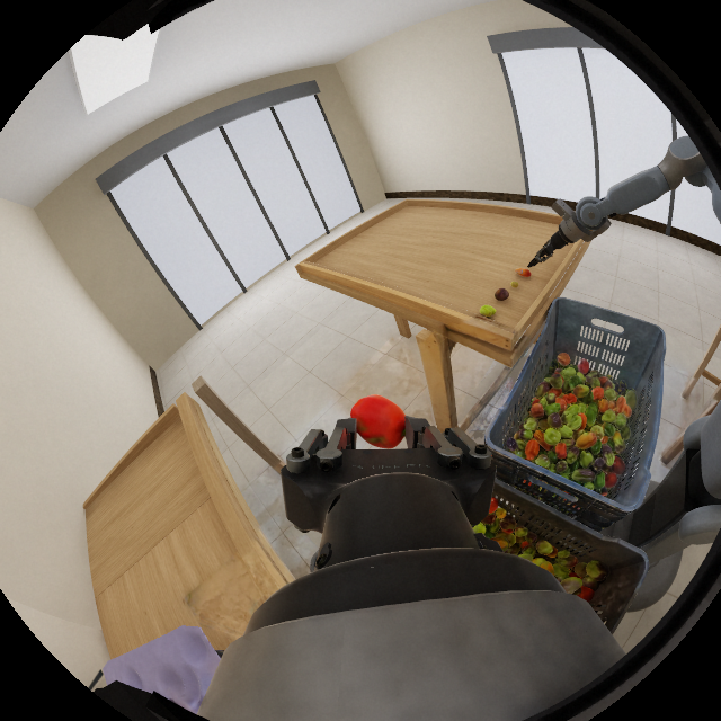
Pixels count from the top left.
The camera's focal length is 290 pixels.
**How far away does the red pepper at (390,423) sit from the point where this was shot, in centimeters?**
Roughly 20.7 centimeters.

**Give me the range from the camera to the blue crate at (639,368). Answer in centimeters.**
Around 65.7 centimeters.

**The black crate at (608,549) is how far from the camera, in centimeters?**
33.6 centimeters or so.

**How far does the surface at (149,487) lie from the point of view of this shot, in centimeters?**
73.4 centimeters from the camera.

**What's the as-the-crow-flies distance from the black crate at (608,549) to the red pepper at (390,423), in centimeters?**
Best guess: 57.3 centimeters.

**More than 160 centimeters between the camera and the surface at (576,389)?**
No.

